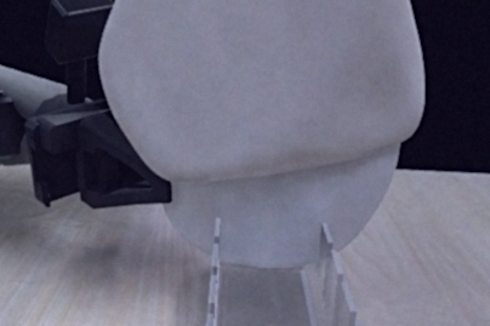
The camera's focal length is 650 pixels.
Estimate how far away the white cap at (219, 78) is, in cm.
39.2
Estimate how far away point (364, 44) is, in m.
0.367
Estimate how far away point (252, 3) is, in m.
0.366
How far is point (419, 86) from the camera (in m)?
0.401
